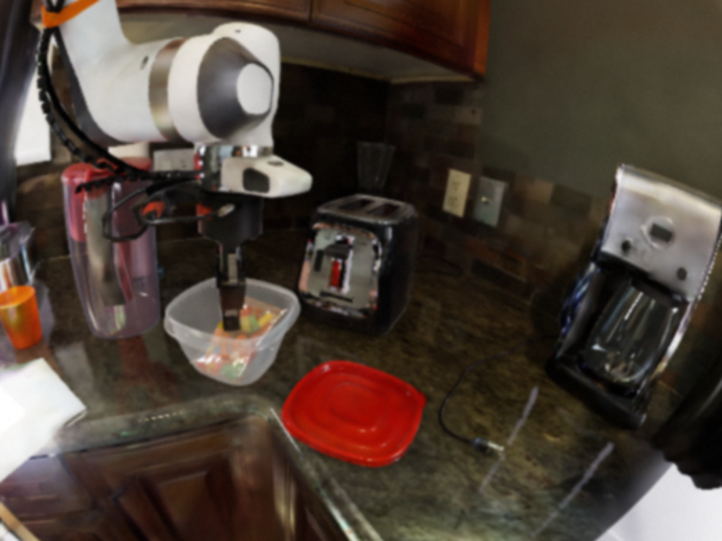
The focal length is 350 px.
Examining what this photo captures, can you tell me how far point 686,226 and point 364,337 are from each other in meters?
0.51

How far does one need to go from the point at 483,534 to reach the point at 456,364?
0.29m

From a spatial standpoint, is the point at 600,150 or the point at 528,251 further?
the point at 528,251

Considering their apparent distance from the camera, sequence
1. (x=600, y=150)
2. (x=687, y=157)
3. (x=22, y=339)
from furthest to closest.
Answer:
(x=600, y=150) > (x=687, y=157) > (x=22, y=339)

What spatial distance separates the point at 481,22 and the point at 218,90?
813 mm

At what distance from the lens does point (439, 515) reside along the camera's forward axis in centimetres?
27.2

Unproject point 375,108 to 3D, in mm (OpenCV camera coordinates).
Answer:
(55, -529, 1061)

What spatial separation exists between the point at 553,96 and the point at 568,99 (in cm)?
3.9

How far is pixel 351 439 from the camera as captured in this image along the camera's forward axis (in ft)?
1.14

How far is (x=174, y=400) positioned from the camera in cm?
35.7

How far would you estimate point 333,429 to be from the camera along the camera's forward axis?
1.173 feet

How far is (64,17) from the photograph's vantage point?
13.9 centimetres

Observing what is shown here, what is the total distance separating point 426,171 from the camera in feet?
3.26

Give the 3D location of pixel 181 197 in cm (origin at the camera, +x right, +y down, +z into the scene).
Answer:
(-17.6, -7.4, 30.7)

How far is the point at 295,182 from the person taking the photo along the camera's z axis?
0.33 metres

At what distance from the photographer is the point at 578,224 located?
0.65 m

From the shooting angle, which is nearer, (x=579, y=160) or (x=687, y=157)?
(x=687, y=157)
